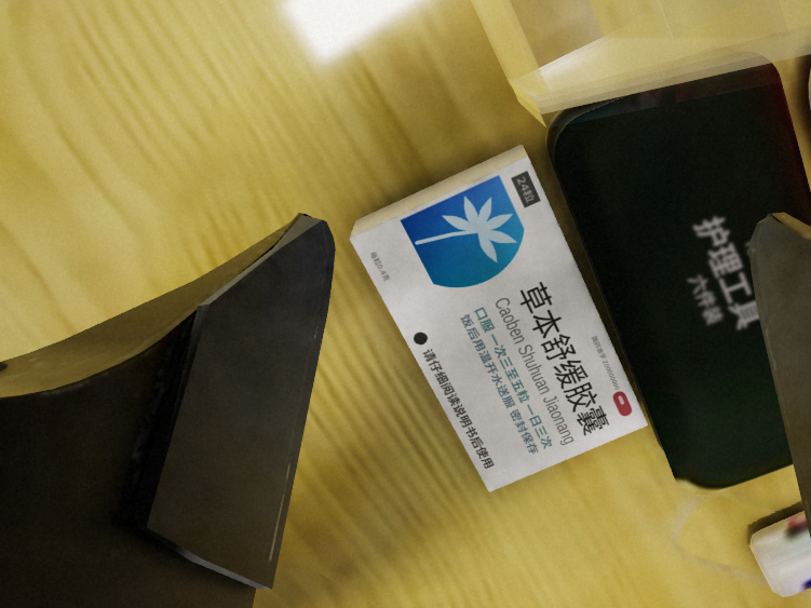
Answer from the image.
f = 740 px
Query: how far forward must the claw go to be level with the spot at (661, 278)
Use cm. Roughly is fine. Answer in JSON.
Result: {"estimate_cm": 6}
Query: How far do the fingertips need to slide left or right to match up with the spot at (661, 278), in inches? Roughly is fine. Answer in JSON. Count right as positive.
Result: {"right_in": 2}
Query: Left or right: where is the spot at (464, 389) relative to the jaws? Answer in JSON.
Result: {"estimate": "left"}
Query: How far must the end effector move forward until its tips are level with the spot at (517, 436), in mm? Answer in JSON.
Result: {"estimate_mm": 14}
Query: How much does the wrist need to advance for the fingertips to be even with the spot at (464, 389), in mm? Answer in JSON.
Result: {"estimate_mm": 28}
